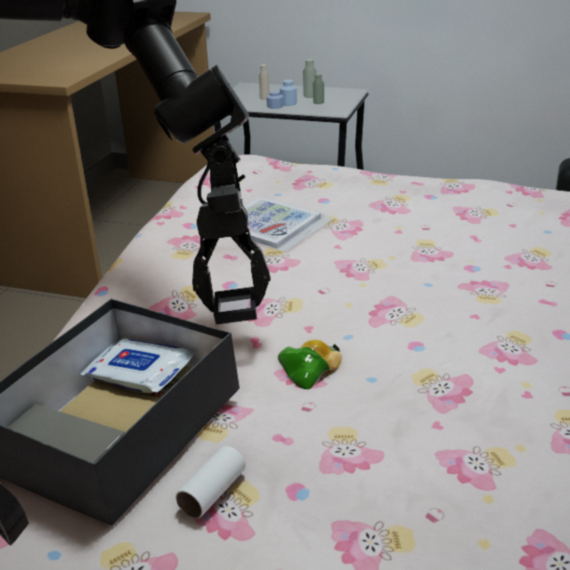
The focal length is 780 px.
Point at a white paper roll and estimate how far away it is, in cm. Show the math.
Location: (212, 472)
Endpoints: (182, 511), (240, 453)
Size in pixels = √((240 - 182)² + (511 - 453)²) = 82 px
Actual size ≈ 10.6 cm
Depth = focal length · actual size / size in pixels = 780 · 10.6 / 82 = 100.8 cm
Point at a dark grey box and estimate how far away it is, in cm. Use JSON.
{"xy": [90, 484], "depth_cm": 97.7}
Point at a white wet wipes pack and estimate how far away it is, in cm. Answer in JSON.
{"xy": [162, 362], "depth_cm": 120.1}
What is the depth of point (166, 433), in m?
1.066
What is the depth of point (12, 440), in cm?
102.8
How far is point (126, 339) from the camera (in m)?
1.280
